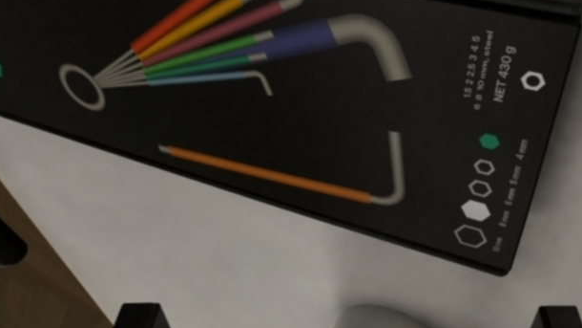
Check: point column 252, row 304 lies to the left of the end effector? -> Yes
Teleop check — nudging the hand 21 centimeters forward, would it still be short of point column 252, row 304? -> No
